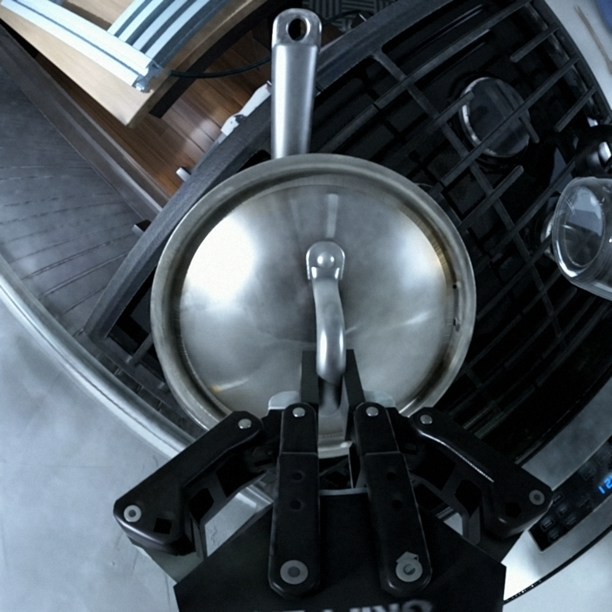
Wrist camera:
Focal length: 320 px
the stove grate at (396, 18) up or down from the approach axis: Up.
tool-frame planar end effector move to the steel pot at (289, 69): Left by 0.8 inches / up by 6.1 inches.
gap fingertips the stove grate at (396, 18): 13.4 inches.
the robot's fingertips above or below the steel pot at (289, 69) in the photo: Below.
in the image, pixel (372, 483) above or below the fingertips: Below.
